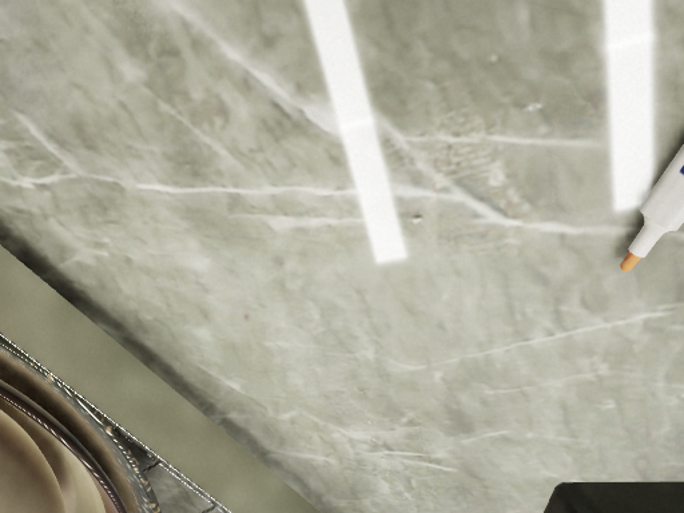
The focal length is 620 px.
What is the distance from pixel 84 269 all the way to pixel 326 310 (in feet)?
0.326

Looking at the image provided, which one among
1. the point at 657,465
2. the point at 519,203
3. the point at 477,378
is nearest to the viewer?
the point at 519,203

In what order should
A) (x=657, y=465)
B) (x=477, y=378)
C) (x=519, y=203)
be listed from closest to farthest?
(x=519, y=203)
(x=477, y=378)
(x=657, y=465)

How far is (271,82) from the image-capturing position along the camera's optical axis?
19.4 cm

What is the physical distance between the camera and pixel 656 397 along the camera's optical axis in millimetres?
260

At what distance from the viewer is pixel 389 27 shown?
0.606 ft

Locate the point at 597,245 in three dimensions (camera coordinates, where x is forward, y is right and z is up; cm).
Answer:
(22.3, 8.4, 0.4)

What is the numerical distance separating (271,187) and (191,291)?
59 millimetres

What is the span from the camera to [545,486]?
0.295 m

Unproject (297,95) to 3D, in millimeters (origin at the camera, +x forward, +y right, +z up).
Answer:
(197, -15, 51)

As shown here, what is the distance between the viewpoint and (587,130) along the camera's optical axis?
0.201 m

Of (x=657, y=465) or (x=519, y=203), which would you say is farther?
(x=657, y=465)

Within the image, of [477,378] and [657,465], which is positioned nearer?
[477,378]

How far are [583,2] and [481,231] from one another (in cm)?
7.6

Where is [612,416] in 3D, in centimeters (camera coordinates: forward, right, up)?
(26.8, 10.6, -6.5)

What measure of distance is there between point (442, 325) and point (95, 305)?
0.467 feet

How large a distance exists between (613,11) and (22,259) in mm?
222

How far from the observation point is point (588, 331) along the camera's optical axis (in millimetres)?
244

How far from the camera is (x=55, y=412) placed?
246 mm

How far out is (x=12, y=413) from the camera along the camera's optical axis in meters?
0.243

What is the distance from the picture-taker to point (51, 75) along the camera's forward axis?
0.195 metres

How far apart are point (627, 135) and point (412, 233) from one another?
0.231ft
